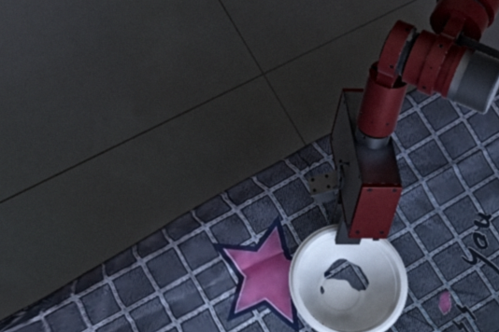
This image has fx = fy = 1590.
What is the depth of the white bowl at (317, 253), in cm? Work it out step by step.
Physical size ≈ 13.9 cm
Edges: (289, 266), (405, 303)
Size in the image = √((405 − 289)² + (303 − 266)²) = 122 px
Distance from the camera = focal length × physical size / size in the image = 1590 × 13.9 / 122 = 181.2 cm
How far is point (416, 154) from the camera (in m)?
1.915
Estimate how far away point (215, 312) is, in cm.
182.1
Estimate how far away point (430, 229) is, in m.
1.898
